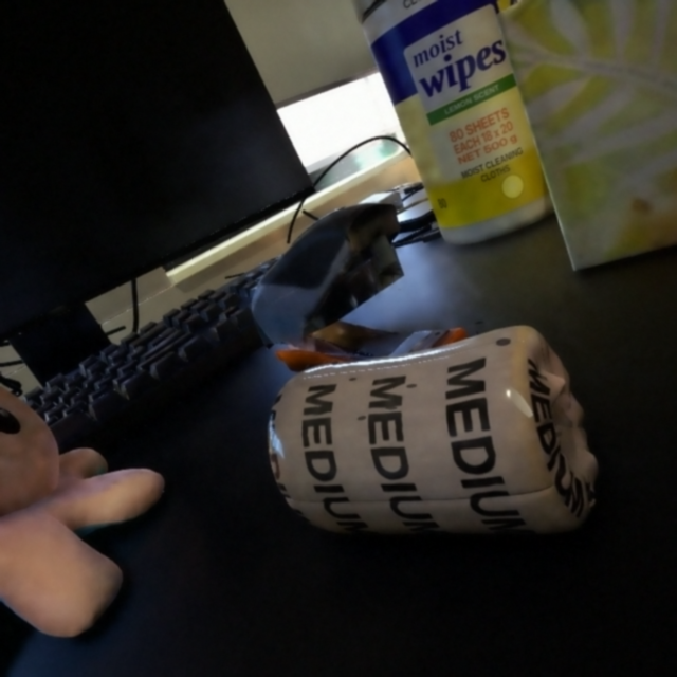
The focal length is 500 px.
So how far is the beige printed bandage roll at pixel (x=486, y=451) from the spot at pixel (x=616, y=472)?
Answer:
~51 millimetres
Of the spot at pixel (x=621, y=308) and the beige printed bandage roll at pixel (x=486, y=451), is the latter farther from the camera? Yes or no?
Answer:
no
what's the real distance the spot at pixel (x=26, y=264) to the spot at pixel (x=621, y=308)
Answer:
~395 millimetres
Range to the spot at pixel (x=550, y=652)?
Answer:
~102 millimetres
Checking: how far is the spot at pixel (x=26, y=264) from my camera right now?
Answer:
~379 millimetres
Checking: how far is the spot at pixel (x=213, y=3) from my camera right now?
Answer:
~467 millimetres
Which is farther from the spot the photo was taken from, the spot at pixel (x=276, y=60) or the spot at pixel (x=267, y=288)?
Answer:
the spot at pixel (x=276, y=60)
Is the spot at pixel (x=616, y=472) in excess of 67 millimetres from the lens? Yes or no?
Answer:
yes
